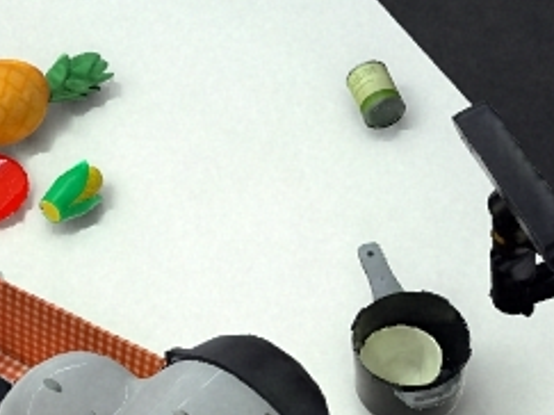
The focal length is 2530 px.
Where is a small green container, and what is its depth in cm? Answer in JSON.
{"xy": [381, 92], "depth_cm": 267.7}
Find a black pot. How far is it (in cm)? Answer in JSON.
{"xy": [425, 306], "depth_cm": 247.9}
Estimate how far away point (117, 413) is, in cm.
164.8
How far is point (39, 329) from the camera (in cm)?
244.7
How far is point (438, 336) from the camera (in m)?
2.505
